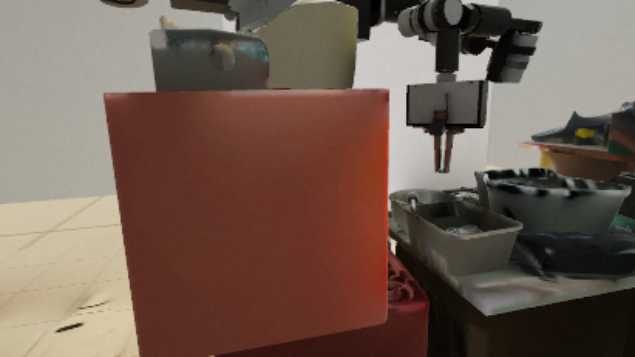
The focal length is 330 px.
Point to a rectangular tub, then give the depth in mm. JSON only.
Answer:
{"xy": [488, 258], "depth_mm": 487}

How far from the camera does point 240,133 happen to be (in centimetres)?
30.8

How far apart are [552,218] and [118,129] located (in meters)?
0.591

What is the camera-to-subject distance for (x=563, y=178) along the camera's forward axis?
1.829 ft

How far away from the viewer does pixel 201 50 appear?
11.68 inches

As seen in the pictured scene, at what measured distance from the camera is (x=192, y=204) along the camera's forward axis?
30.9 centimetres

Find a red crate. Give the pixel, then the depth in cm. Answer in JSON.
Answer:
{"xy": [281, 261], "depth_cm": 34.1}

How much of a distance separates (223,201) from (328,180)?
10.4 cm

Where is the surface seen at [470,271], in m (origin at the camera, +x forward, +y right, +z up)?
(0.487, 0.222, -0.135)

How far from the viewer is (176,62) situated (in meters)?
0.290

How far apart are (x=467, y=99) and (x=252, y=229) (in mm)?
480

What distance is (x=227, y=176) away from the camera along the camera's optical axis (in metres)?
0.313

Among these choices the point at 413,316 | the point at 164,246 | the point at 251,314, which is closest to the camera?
the point at 164,246

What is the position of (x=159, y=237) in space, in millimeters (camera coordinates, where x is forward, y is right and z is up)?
(308, -146, -54)

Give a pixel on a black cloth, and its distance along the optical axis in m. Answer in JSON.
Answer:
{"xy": [623, 243], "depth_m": 0.483}

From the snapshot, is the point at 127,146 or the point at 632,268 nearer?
the point at 127,146

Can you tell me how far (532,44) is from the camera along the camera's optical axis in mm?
806

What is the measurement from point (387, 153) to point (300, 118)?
100mm

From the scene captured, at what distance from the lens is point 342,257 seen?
1.171 ft

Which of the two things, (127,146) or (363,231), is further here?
(363,231)
